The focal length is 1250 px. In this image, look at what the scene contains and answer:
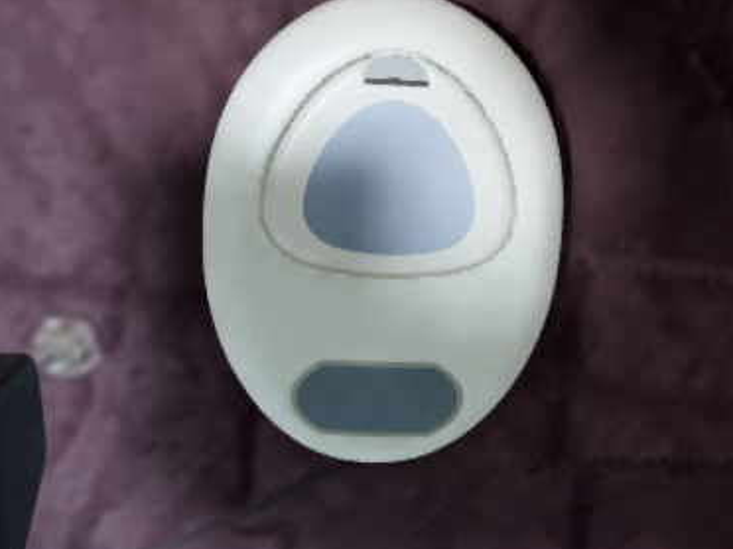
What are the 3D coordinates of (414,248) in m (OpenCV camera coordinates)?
(0.007, -0.004, 0.184)

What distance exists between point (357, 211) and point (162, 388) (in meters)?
0.05

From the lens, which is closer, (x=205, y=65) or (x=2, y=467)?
(x=2, y=467)

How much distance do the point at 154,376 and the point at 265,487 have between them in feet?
0.09

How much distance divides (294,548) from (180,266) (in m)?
0.06

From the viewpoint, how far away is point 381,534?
0.721 feet

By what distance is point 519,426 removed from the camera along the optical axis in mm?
214

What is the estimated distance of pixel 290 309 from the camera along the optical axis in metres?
0.19

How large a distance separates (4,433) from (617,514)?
143 millimetres

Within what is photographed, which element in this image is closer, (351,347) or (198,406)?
(351,347)

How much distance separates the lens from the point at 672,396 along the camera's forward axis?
0.699 feet

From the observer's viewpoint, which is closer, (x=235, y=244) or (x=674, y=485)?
(x=235, y=244)

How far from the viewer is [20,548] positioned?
0.10 meters

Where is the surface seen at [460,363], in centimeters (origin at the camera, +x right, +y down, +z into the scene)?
(1.4, 1.4, 19.1)

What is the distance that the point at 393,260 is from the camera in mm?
184

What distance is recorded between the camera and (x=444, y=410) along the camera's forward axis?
19.5cm

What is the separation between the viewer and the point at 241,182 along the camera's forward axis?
0.597 feet
